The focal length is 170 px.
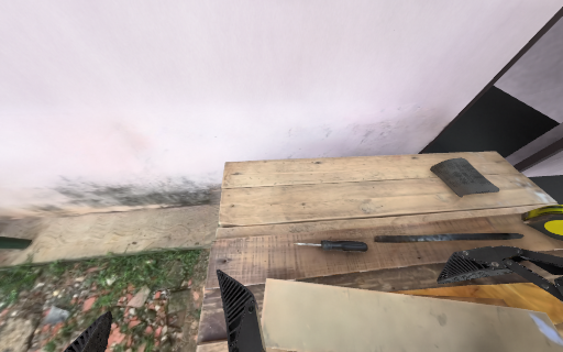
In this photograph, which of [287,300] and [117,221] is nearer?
[287,300]

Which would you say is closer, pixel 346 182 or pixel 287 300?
pixel 287 300

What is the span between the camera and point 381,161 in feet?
1.656

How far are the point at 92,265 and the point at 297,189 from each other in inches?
57.40

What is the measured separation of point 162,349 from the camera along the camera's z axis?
2.906 ft

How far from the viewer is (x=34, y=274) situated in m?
1.005

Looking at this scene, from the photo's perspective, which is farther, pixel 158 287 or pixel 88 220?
pixel 88 220

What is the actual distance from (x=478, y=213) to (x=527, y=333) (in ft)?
0.856

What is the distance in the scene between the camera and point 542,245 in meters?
0.357

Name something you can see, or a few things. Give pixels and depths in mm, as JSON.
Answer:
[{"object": "black handled screwdriver", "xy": [337, 244], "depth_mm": 321}, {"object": "grey sandpaper sheet", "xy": [465, 176], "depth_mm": 482}, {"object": "brown wooden plank", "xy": [246, 255], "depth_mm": 319}, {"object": "dark steel file", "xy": [504, 237], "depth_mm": 361}]

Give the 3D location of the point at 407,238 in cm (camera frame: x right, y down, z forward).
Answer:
(26.0, 12.8, 35.0)

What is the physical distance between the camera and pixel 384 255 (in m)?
0.331

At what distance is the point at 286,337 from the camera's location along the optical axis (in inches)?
8.79

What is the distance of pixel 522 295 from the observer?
30.2 centimetres

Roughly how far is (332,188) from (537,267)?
16.91 inches

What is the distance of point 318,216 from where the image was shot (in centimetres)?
39.2

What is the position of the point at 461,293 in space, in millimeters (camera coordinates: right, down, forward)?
(318, 207, 300)

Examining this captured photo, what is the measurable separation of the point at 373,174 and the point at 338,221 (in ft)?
0.621
